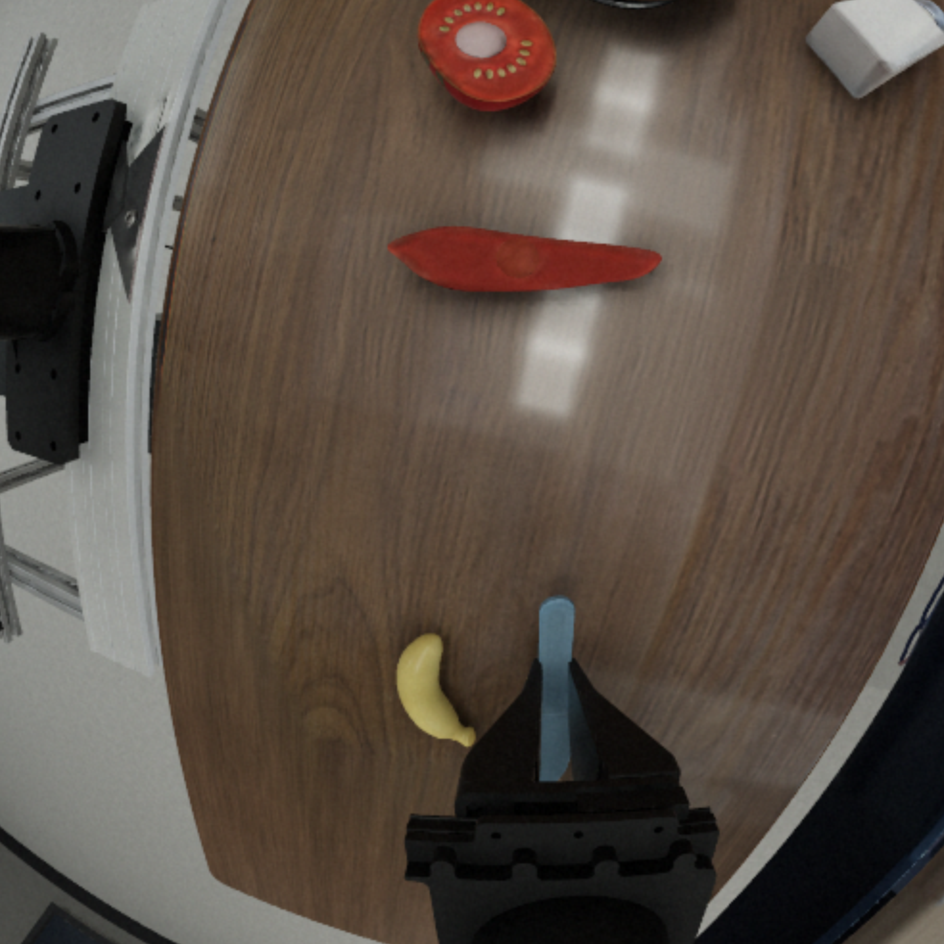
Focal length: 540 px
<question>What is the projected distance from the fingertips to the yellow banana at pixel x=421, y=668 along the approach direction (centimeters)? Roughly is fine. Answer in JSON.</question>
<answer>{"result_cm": 2}</answer>
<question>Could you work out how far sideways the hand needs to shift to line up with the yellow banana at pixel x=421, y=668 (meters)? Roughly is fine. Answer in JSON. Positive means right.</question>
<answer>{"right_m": -0.06}</answer>
